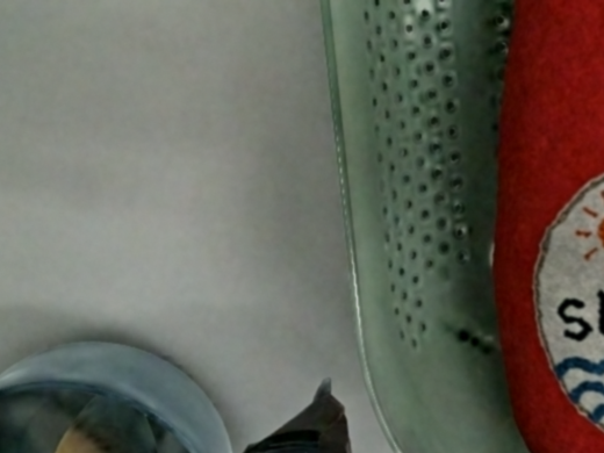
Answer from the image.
**Question:** How far does the arm still need to advance before the fingertips are even with the surface at 501,282?
**Answer:** ~0.083 metres

**Question:** In the direction the gripper is pointing, how far off is the surface at 602,379?
**Answer:** ~0.059 metres

**Question:** gap between jaw tips and the surface at 213,228?
**Answer:** ~0.157 metres

**Question:** what's the side-to-side gap from the fingers to the surface at 501,282
**Answer:** 0.019 metres right

**Question:** teleop check: sideways distance from claw to the surface at 602,379?
**Answer:** 0.044 metres right

**Question:** Vertical offset of the surface at 501,282 w.r.t. gripper axis, tool frame.
**Answer:** 0.016 metres up

